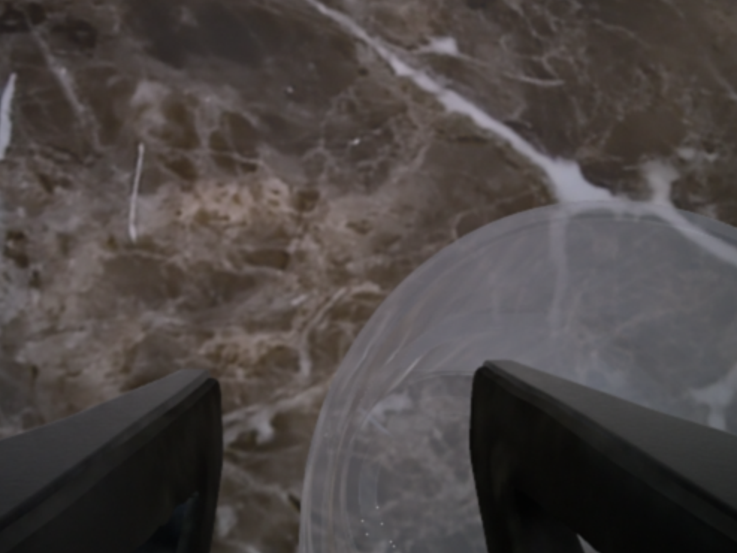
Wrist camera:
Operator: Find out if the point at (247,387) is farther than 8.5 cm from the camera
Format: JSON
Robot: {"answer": true}
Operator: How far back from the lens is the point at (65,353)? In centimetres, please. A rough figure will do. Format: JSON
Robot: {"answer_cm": 16}
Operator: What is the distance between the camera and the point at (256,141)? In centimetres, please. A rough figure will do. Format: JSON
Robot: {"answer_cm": 18}
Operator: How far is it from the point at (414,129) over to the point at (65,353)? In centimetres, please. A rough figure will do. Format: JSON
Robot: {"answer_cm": 11}
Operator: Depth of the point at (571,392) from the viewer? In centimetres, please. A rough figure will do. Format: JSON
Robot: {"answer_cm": 7}
